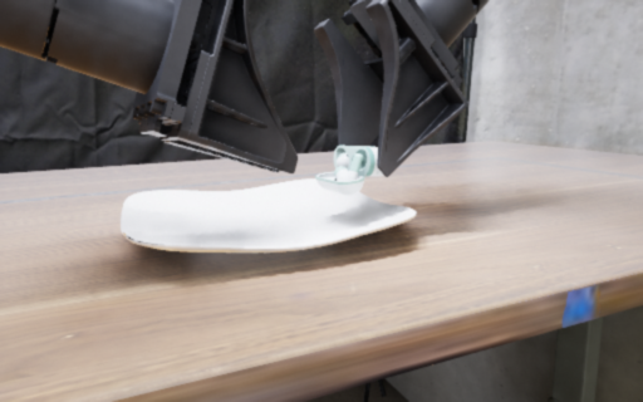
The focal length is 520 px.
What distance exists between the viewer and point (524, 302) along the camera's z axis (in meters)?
0.28

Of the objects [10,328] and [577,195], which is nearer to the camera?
[10,328]

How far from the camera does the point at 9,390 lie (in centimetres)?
20.4

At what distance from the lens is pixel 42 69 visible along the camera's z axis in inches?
32.85

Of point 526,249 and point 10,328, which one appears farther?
point 526,249

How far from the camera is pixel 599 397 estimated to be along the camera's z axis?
3.382 feet

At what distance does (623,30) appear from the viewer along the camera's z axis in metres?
0.92

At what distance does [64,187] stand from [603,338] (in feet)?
3.24

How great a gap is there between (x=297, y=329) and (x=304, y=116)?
802 millimetres

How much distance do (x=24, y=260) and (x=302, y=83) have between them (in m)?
0.72

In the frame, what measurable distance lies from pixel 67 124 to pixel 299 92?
16.33 inches

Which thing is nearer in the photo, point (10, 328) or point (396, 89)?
point (10, 328)

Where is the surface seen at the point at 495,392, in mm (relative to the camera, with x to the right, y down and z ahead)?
(438, 483, 1307)

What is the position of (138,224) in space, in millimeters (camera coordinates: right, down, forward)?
(-142, 18, 404)

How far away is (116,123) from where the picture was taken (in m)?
0.88

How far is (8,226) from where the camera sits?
0.47 meters

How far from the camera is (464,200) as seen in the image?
0.55 m

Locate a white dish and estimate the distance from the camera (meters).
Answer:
(155,219), 0.425 meters
